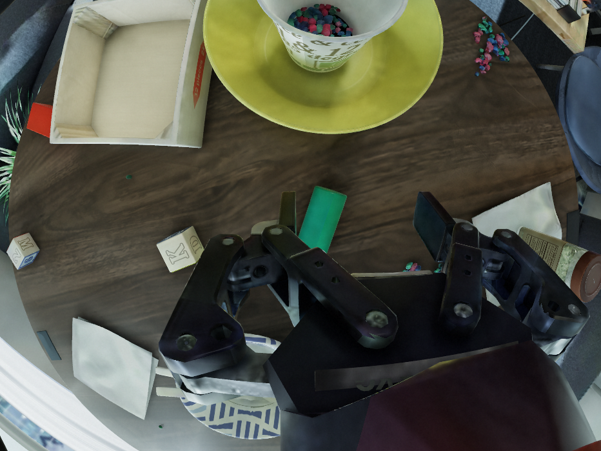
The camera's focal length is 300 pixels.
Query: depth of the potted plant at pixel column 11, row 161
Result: 67.7 centimetres
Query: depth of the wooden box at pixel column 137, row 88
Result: 24.4 centimetres
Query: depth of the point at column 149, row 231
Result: 27.8 centimetres
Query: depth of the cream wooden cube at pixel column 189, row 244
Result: 25.5 centimetres
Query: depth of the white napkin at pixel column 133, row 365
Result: 30.3 centimetres
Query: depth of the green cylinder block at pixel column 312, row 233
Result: 25.0 centimetres
